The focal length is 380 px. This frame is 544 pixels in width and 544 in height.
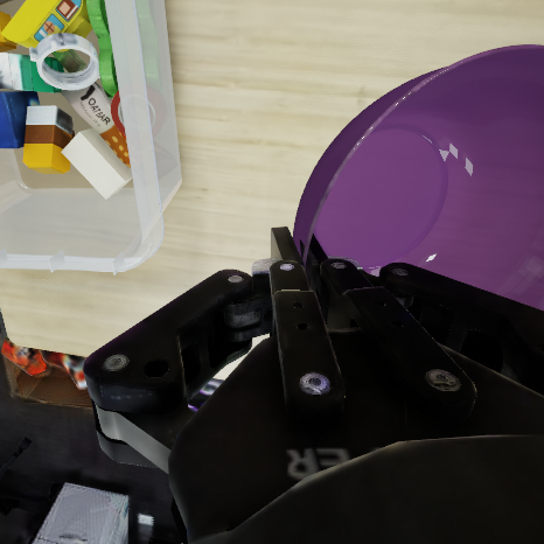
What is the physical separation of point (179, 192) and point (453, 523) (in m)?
0.41

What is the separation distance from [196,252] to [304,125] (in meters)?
0.19

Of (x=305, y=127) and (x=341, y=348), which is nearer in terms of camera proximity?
(x=341, y=348)

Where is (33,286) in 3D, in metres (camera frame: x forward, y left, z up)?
(0.486, 0.325, -0.019)

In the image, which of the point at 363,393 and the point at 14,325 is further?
the point at 14,325

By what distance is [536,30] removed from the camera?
32.8 cm

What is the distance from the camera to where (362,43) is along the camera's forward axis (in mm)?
336

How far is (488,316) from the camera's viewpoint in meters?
0.11

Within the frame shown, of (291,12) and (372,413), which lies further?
(291,12)

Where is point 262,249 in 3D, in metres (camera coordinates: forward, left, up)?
(0.439, 0.013, 0.028)

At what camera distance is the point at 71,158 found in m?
0.36

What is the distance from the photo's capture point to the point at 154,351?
90 mm

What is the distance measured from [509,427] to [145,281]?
44.3 centimetres

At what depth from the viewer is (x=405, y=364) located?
0.08 m

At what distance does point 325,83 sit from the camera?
0.35 metres

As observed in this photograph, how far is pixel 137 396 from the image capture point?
3.21 inches

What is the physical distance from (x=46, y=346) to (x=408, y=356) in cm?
58.4
